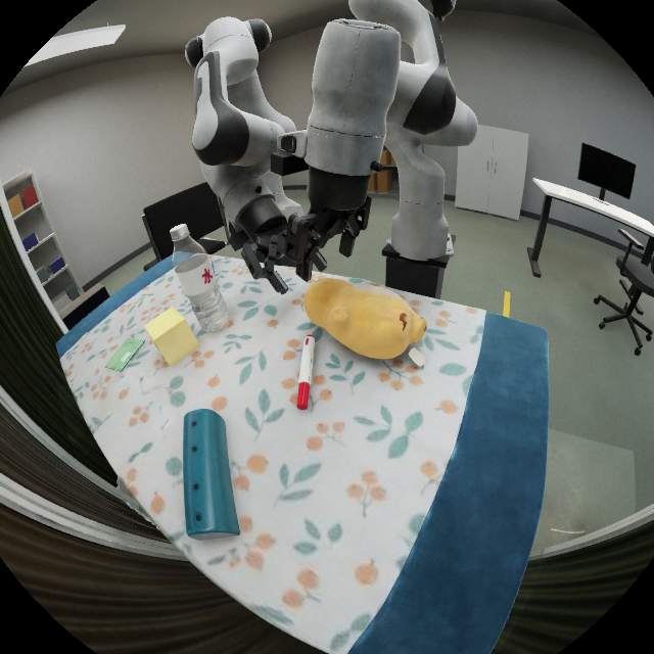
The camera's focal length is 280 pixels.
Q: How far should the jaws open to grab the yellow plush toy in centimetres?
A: I'd estimate 10.0 centimeters.
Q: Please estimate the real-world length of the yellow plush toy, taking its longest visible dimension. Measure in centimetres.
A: Roughly 17.9 centimeters at its longest.
